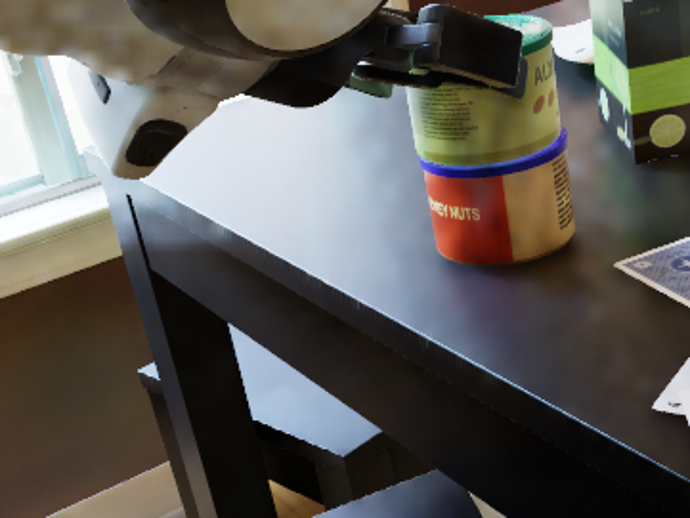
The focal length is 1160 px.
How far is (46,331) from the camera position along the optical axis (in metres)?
1.673

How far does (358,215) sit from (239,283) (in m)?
0.124

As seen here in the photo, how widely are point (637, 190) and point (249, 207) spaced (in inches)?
10.83

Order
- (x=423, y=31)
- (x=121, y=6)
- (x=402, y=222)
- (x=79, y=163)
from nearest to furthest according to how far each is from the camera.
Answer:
(x=121, y=6) < (x=423, y=31) < (x=402, y=222) < (x=79, y=163)

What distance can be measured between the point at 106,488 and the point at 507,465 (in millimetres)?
1286

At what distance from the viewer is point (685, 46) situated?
0.747 metres

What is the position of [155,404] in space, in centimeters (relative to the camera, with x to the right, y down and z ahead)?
(-21.5, 16.6, 134.5)

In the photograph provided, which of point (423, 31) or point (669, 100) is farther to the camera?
point (669, 100)

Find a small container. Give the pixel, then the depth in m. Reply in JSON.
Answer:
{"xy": [494, 215], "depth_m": 0.648}

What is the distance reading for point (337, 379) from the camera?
0.758 meters

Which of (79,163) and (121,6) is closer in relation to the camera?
(121,6)

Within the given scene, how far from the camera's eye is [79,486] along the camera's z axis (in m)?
1.755

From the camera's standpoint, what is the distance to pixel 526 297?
0.620m

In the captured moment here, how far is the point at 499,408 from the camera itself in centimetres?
55.6

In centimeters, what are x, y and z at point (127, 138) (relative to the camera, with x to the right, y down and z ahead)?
(-9.3, -5.2, 51.1)

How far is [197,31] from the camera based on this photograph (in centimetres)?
35.0

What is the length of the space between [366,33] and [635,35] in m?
0.277

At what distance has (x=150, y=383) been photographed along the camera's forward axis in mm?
1326
